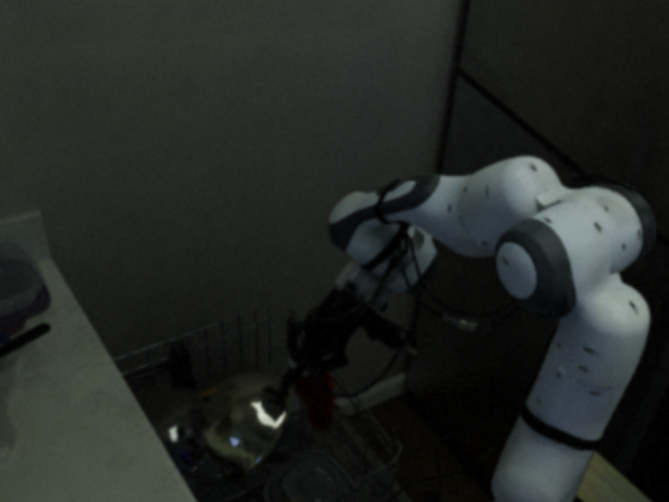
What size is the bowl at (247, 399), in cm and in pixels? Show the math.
Real span ≈ 17.1 cm
Opposite edges: (215, 461), (273, 374)
Span in pixels = √((273 - 215)² + (461 - 374)²) = 105 px
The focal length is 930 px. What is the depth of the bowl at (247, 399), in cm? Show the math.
Depth = focal length · real span / span in pixels = 930 · 17.1 / 105 = 151.5 cm
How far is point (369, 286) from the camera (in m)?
1.50
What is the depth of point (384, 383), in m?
2.81
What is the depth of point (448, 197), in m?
1.23
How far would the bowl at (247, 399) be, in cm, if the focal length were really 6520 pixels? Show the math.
Depth = focal length · real span / span in pixels = 6520 · 17.1 / 105 = 1061.8 cm
